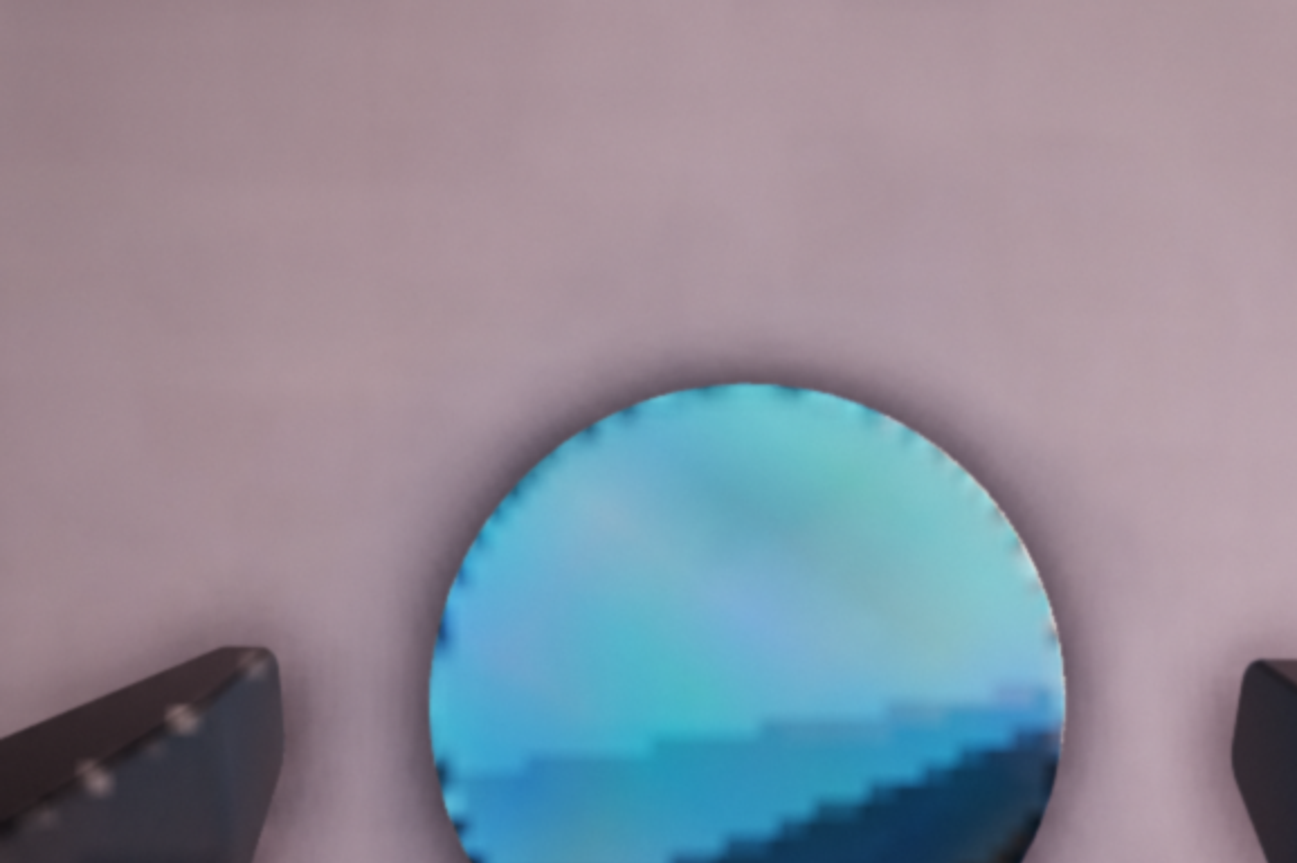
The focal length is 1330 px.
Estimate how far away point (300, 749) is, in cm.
12.1
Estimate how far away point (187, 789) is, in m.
0.090
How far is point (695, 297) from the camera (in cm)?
12.3
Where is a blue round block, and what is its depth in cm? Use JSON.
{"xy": [612, 740], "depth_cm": 10.7}
